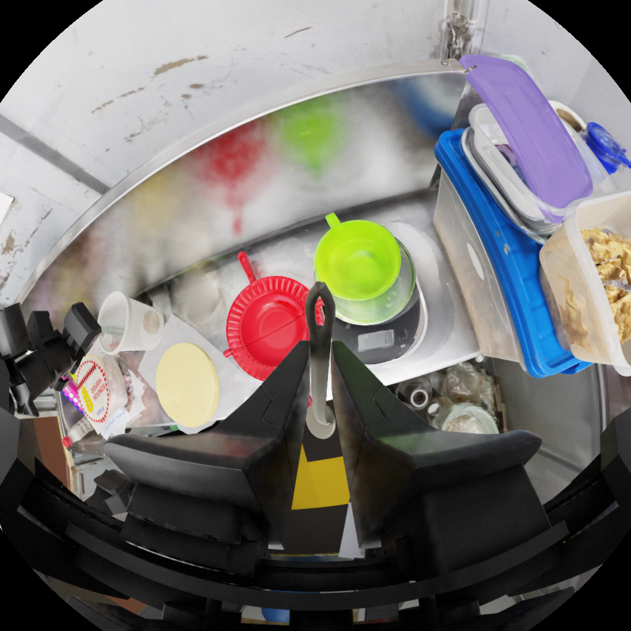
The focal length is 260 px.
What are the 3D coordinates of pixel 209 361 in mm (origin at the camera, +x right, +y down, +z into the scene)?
(-188, 81, 434)

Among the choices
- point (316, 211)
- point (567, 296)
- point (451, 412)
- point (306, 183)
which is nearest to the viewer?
point (567, 296)

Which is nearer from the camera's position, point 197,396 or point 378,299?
point 378,299

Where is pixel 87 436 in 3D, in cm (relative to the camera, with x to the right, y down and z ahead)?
(-77.6, 41.3, 58.5)

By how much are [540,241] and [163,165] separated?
38.0cm

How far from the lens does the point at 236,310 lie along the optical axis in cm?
41.5

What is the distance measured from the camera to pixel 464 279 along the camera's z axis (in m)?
0.345

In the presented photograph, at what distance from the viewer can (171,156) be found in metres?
0.187

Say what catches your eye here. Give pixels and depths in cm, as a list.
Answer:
- green plastic cup [344,255]: 37.6 cm
- translucent plastic container [560,252]: 15.0 cm
- metal spoon [319,357]: 10.6 cm
- purple plastic lid [565,175]: 15.1 cm

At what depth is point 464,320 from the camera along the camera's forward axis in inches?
14.63

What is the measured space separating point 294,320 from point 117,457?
39.0cm

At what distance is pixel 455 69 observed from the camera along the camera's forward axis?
138mm

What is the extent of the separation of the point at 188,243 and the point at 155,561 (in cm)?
41.5

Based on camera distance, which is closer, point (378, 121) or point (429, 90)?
point (429, 90)

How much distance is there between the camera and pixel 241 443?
0.136 ft

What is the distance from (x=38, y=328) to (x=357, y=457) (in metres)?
0.458

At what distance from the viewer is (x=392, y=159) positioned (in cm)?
29.0

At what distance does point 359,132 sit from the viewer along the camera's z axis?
0.740ft
